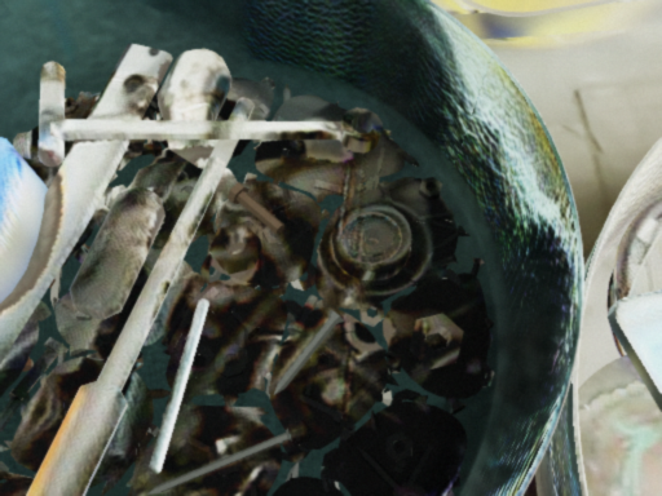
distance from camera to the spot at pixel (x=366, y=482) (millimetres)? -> approx. 250 mm
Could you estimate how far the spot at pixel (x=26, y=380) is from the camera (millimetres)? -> approx. 275 mm
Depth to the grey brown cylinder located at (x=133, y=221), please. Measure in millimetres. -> approx. 280 mm
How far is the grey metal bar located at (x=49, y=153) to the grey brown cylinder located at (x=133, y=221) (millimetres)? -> approx. 44 mm
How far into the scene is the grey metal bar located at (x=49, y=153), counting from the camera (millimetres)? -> approx. 279 mm
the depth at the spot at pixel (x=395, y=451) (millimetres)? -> approx. 252 mm
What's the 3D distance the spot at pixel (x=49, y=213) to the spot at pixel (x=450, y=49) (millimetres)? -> approx. 175 mm
